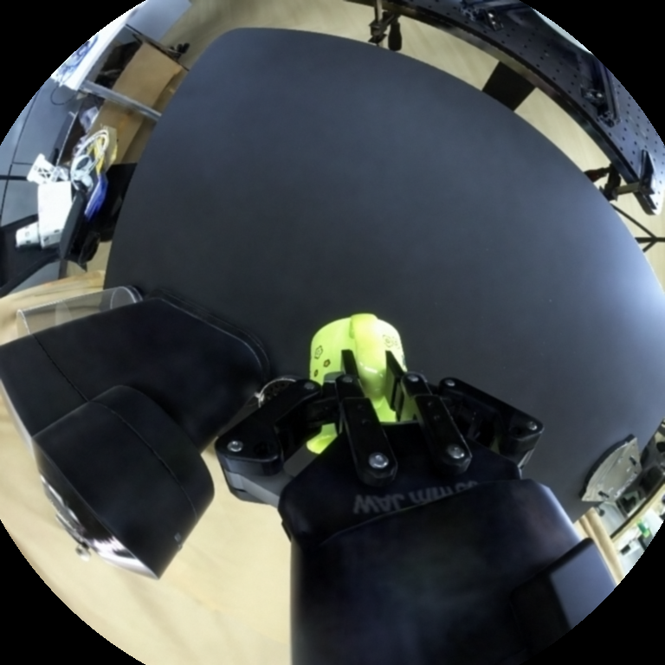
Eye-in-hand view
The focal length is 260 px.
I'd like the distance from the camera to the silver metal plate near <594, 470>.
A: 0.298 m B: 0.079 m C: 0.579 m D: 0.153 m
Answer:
A: 0.298 m
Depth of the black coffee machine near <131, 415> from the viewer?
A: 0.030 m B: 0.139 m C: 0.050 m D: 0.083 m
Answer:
B: 0.139 m
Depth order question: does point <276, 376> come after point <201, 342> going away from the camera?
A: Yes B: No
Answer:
A: Yes
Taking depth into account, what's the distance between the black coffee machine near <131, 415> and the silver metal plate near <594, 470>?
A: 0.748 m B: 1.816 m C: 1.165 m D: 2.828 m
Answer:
A: 0.748 m
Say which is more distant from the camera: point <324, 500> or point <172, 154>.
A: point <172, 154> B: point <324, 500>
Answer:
A: point <172, 154>
